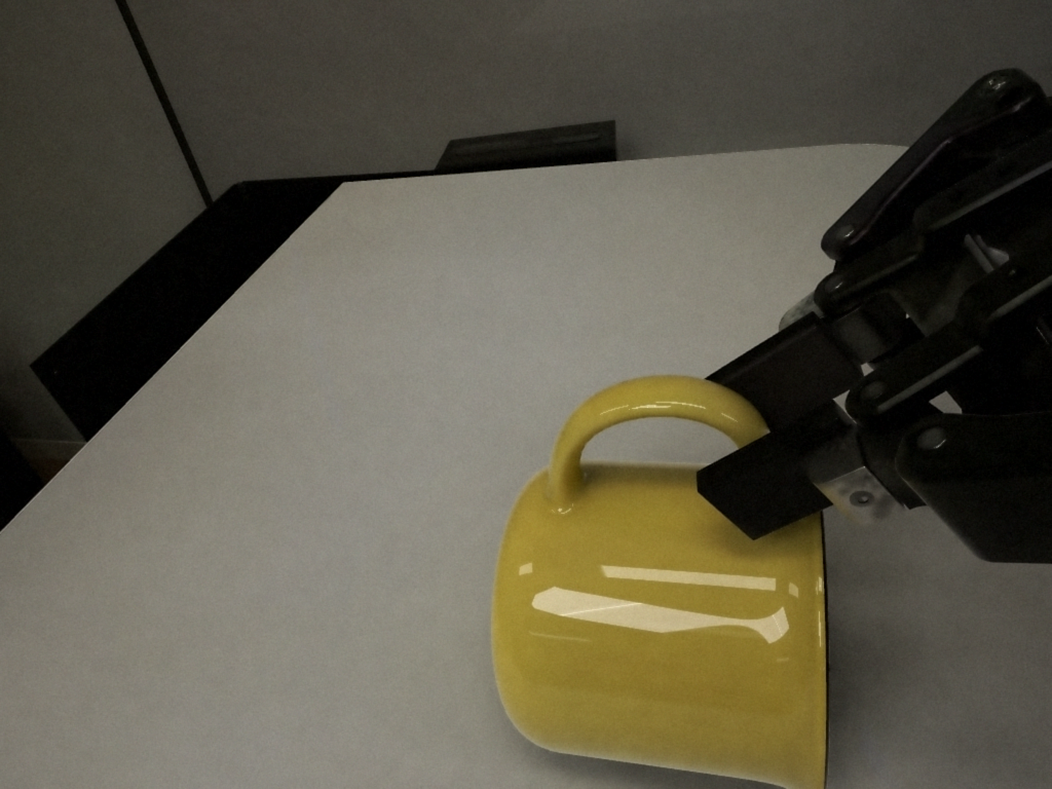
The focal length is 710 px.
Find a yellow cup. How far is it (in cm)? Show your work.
Location: (646, 666)
Opposite edges: (660, 375), (660, 767)
Span in the image = 767 - 375 = 392 px
Physical span ~ 10.3 cm
Depth = focal length * physical span / span in the image = 710 * 10.3 / 392 = 18.7 cm
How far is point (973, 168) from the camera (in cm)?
17.9
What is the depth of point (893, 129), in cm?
84.3
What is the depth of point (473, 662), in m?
0.266
